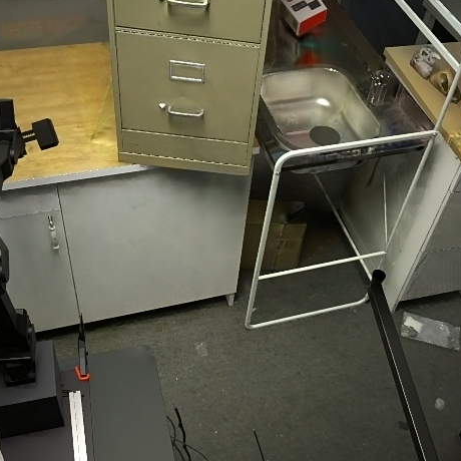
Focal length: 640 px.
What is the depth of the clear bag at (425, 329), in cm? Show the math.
True size ≈ 24.0 cm
Opposite edges: (401, 323), (458, 338)
Size in pixels = √((458 - 401)² + (338 - 323)²) = 59 px
Depth = focal length · true size / size in pixels = 640 · 24.0 / 59 = 260.3 cm
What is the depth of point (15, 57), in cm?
213.8
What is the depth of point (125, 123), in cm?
174.3
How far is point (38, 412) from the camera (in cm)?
138.5
